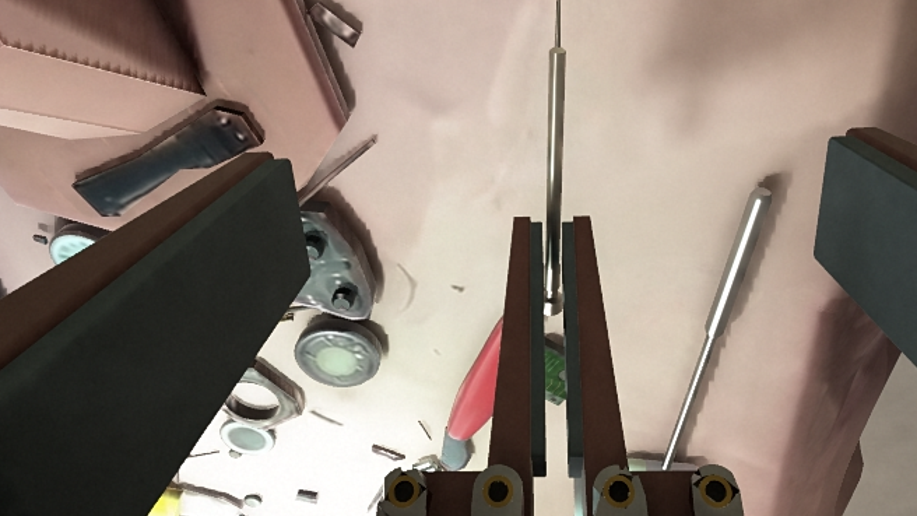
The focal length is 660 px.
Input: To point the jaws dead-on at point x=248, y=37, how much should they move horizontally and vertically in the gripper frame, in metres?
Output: 0.084 metres left, then 0.014 metres up
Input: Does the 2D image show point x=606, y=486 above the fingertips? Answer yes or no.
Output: no
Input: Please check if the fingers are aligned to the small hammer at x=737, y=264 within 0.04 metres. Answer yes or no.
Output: no
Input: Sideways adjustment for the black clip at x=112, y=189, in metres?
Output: 0.138 metres left
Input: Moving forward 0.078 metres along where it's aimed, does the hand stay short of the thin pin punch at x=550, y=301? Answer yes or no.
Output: no
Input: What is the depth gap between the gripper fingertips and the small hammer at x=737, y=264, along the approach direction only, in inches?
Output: about 3.8 inches
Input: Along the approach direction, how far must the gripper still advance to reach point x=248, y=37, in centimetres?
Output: about 8.5 centimetres
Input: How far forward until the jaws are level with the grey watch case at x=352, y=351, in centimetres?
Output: about 10.8 centimetres
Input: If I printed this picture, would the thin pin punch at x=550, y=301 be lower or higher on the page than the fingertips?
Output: lower
